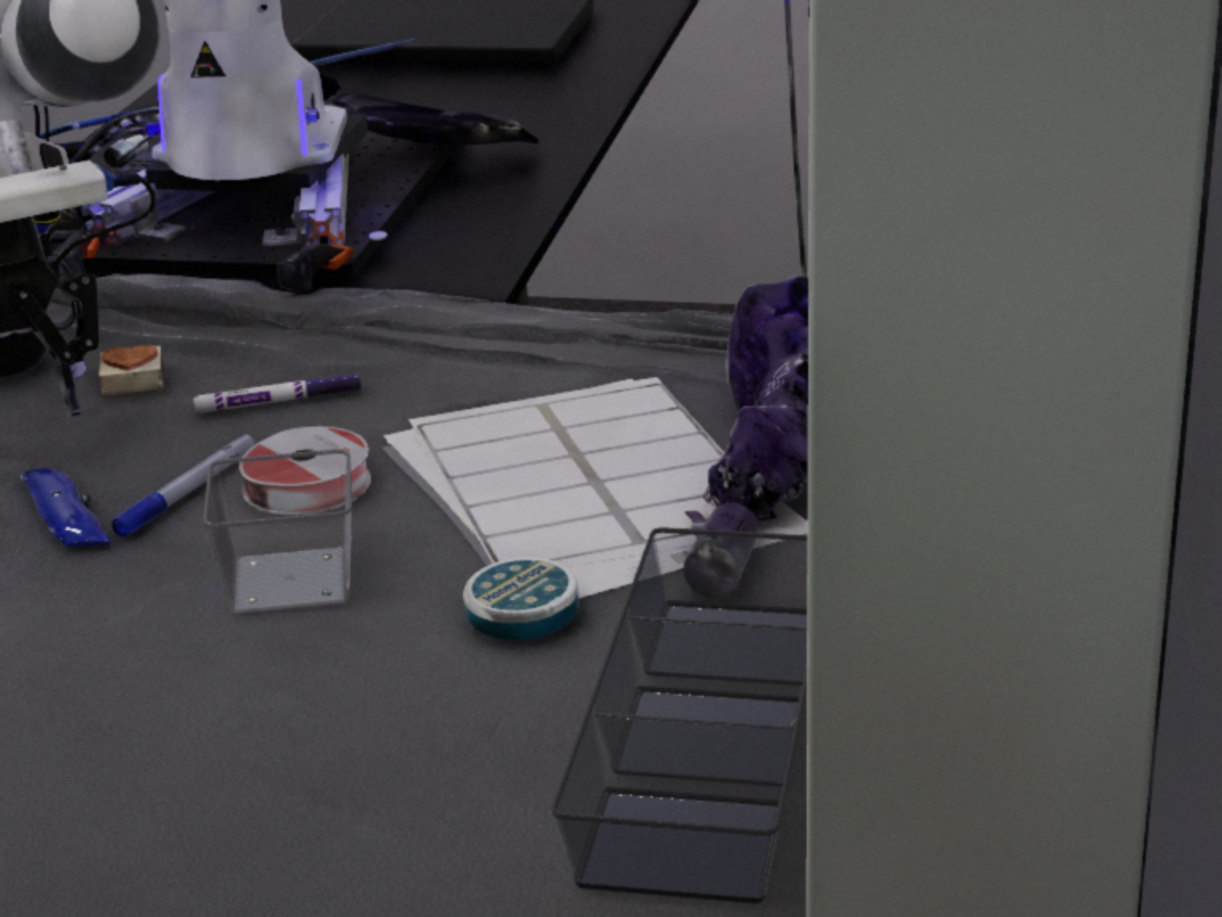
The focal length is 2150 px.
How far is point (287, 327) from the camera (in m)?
1.935
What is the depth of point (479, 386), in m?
1.808
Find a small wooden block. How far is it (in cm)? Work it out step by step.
Location: (142, 374)
Edge pixels: (98, 372), (163, 365)
Span in the image = sqrt((163 - 98)^2 + (372 - 365)^2) = 65 px
Physical span: about 5.4 cm
Distance from the camera = focal length * physical span / span in the image = 2150 * 5.4 / 65 = 178.6 cm
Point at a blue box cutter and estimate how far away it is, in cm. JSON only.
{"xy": [62, 491], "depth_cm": 163.4}
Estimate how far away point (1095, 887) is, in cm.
77.2
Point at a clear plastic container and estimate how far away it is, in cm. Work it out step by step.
Location: (299, 497)
Edge pixels: (208, 538), (351, 525)
Span in the image = sqrt((351 - 208)^2 + (538 - 525)^2) = 144 px
Physical span: about 9.6 cm
Distance from the camera = focal length * physical span / span in the image = 2150 * 9.6 / 144 = 143.3 cm
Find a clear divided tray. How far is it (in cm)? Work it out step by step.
Location: (715, 656)
Edge pixels: (593, 691), (798, 732)
Span in the image = sqrt((798 - 593)^2 + (732 - 691)^2) = 209 px
Physical span: about 12.7 cm
Distance from the camera = focal length * physical span / span in the image = 2150 * 12.7 / 209 = 130.6 cm
